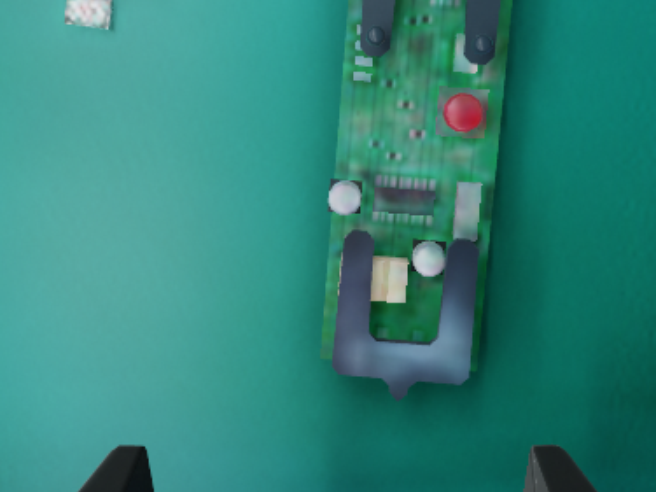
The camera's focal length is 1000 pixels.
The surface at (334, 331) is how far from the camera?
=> 16.3 cm
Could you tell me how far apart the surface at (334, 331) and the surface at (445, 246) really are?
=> 2.3 cm
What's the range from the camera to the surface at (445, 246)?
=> 16.6 cm
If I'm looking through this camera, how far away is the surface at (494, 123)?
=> 16.4 cm
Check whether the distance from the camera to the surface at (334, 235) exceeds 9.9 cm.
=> yes
